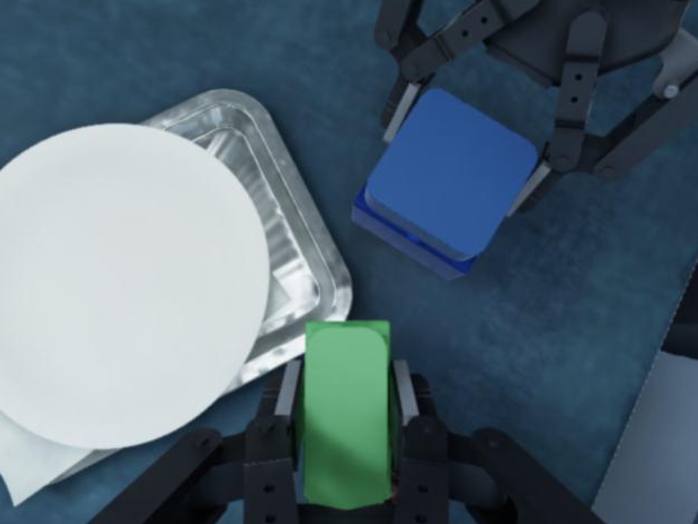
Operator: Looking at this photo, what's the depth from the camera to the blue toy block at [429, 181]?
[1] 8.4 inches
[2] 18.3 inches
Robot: [1] 8.4 inches
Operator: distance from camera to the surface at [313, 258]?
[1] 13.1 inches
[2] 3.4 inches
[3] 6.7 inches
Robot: [1] 13.1 inches
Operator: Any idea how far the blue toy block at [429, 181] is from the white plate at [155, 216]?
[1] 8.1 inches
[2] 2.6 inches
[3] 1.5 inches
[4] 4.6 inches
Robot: [1] 8.1 inches
